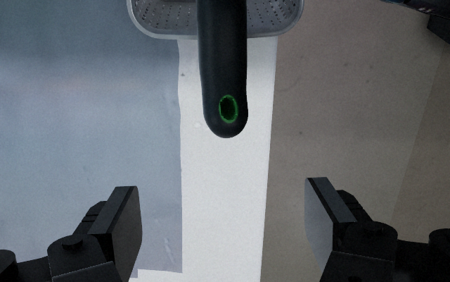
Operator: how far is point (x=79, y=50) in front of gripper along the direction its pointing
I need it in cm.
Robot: about 18.7 cm
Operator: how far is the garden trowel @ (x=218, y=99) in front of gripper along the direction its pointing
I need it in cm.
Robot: about 8.7 cm
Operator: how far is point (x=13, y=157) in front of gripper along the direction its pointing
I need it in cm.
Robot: about 21.0 cm
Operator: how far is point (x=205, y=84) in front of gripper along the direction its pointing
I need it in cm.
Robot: about 9.2 cm
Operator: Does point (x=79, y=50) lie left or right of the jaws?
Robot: left
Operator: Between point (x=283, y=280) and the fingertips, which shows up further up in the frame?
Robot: the fingertips
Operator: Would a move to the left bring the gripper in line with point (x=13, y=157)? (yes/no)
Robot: yes
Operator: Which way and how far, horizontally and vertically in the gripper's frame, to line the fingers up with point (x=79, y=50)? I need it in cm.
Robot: 10.2 cm left, then 3.9 cm up
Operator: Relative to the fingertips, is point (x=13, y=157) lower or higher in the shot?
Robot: higher
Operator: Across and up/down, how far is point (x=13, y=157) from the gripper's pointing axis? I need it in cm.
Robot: 17.0 cm left, then 4.9 cm down
